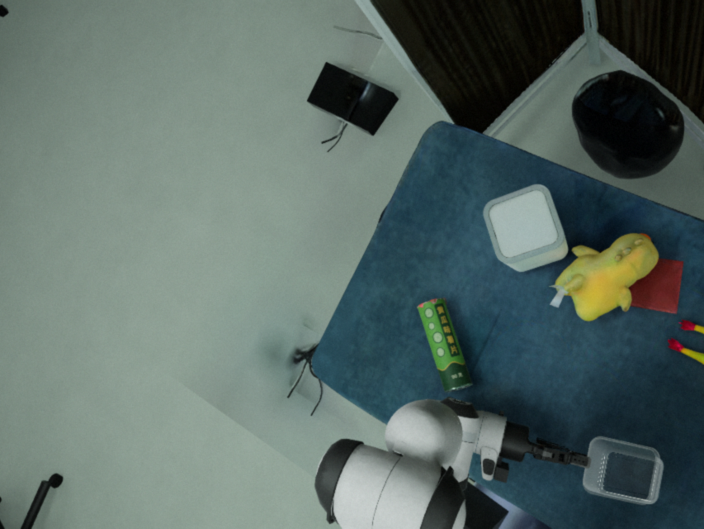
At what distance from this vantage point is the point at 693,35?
151.9cm

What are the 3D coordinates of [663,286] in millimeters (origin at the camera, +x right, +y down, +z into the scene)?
(651, 46, 1382)

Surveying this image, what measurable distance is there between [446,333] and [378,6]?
2.312 feet

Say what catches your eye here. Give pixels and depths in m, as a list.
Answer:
- white trash bin [538, 239]: 1.336 m
- clear plastic container [630, 474]: 1.279 m
- green can [445, 336]: 1.486 m
- yellow plush toy [592, 277]: 1.349 m

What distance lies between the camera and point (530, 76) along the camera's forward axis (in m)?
2.01

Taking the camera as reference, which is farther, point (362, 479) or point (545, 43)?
point (545, 43)

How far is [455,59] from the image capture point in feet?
5.39

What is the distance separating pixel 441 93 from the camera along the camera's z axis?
5.632 feet

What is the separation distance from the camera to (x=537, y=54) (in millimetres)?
1942

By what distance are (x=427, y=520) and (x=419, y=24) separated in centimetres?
102.8

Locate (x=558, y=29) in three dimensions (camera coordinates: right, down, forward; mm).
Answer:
(599, -681, 1921)

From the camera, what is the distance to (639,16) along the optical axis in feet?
5.54

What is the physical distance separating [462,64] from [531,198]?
1.659 ft

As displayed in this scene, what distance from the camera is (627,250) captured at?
1.32 metres

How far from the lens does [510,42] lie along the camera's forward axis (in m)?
1.78

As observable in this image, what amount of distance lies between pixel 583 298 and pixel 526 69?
0.88 m

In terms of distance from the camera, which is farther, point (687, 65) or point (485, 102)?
point (485, 102)

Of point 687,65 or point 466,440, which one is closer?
point 466,440
